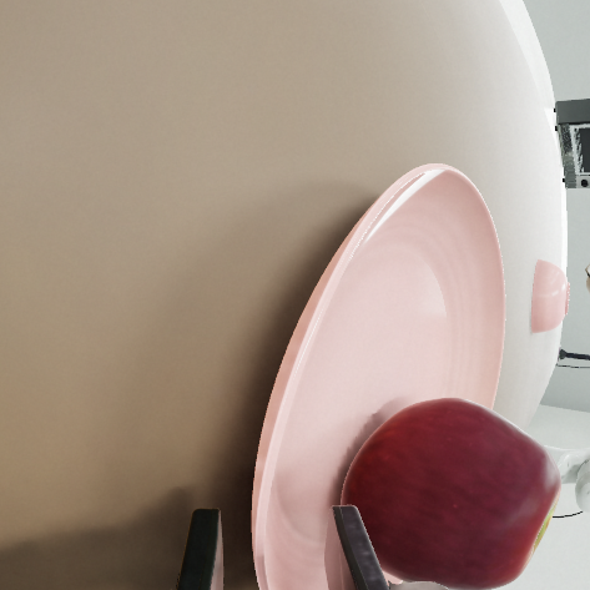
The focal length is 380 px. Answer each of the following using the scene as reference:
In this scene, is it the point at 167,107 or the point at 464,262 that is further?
the point at 464,262

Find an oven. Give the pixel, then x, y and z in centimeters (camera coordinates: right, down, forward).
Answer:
(583, 152), at (111.0, -50.6, 106.9)

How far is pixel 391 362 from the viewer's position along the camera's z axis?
157 mm

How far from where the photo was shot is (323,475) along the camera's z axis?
0.13m

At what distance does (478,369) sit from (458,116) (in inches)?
6.49

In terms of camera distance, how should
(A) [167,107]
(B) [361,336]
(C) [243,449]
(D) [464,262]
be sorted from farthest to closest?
(D) [464,262], (B) [361,336], (C) [243,449], (A) [167,107]

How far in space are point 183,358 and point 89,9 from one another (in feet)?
0.30

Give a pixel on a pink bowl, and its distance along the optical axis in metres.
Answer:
(544, 297), 0.477 metres

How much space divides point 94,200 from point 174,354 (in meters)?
0.04

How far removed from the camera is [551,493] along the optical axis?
0.303 feet

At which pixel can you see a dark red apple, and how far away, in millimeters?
[430,523], 100 millimeters

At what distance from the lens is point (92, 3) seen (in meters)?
0.06

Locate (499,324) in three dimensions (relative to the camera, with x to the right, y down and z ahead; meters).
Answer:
(0.125, 0.019, 0.206)

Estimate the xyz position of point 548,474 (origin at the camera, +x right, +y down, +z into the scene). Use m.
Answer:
(0.085, 0.059, 0.096)

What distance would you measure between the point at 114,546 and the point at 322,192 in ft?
0.42

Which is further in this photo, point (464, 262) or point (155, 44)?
point (464, 262)

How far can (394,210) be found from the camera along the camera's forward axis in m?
0.12

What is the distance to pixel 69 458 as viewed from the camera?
2.78 inches

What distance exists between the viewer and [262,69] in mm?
100

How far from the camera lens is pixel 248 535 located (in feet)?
0.38
